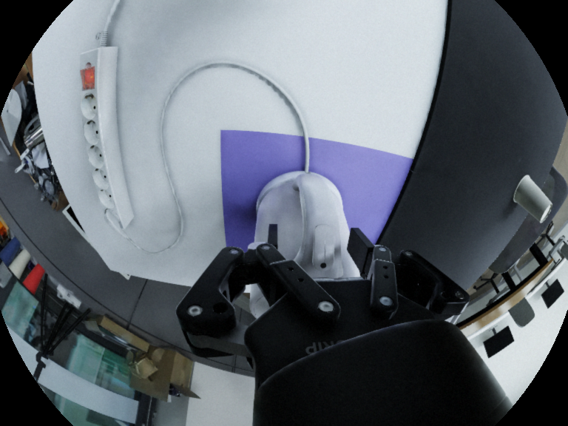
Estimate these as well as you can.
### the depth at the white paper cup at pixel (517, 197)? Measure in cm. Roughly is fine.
28 cm.

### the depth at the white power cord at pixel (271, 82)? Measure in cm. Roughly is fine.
21 cm.

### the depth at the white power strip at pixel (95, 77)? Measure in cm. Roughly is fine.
15 cm.

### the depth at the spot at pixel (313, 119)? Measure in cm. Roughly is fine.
25 cm.

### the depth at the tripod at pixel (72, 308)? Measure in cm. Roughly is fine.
73 cm.

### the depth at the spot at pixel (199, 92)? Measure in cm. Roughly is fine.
22 cm.

